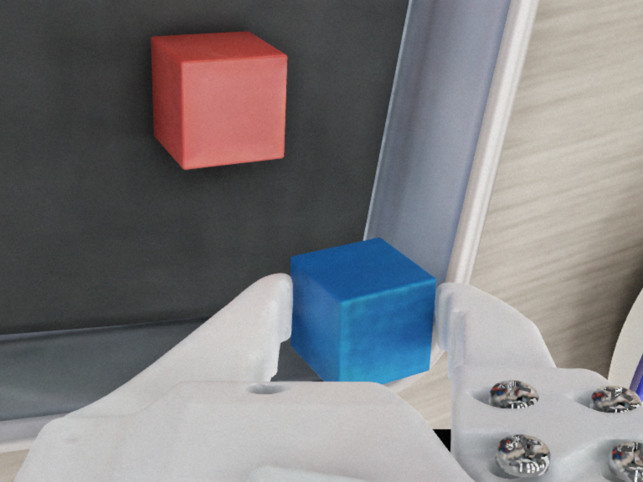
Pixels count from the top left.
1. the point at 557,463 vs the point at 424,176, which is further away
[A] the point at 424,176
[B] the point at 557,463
A
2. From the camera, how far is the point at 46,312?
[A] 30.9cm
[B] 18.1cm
B
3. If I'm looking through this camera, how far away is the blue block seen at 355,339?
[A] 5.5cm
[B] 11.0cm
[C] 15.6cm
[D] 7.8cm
C
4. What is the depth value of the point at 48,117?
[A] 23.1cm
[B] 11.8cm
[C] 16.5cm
C
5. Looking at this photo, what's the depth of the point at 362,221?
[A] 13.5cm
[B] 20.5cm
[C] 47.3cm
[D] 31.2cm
B
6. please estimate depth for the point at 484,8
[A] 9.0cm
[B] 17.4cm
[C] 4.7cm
B
